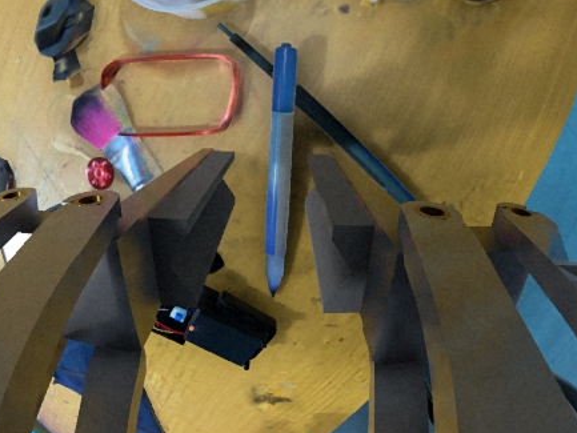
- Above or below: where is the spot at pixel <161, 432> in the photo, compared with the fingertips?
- below
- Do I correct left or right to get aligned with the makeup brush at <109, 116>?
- left
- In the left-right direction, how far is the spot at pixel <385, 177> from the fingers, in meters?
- right 0.051 m
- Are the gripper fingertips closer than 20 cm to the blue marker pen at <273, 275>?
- yes
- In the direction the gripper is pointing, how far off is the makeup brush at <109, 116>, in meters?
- 0.035 m
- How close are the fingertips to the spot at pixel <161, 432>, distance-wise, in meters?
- 0.243 m
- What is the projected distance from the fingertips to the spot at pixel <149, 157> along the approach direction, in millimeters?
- 41 mm
